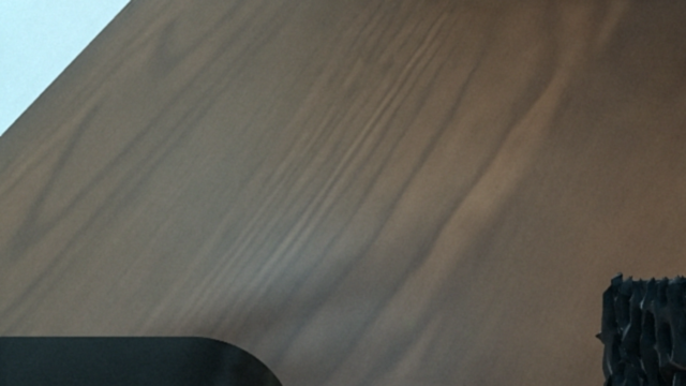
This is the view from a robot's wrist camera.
how far do I still have to push forward to be even with pixel (555, 76)
Answer in a sentence.
Answer:
Only counting the approach direction, pixel (555, 76) is forward of the fingertip plane by 22.5 cm.
In the wrist image, what vertical offset does pixel (555, 76) have from the end effector's pointing axis? Answer in a sentence.
Answer:
In the eye-in-hand camera, the up/down gap between the gripper's aim and pixel (555, 76) is 1.7 cm up.
For this frame, decide whether the end effector is aligned with pixel (223, 176) to within 3 cm. Reply YES or NO.
Answer:
NO
Along the approach axis only, how far from the fingertips to pixel (223, 176)? Answer in a sentence.
Answer:
The along-axis distance from the fingertips to pixel (223, 176) works out to 26.2 cm.
Distance of pixel (35, 240) from the gripper fingertips? Tell me briefly.
Answer:
Distance from the fingertips to pixel (35, 240): 33.2 cm.
Horizontally speaking, is pixel (555, 76) right of the tool tip? Reply YES or NO.
Answer:
YES
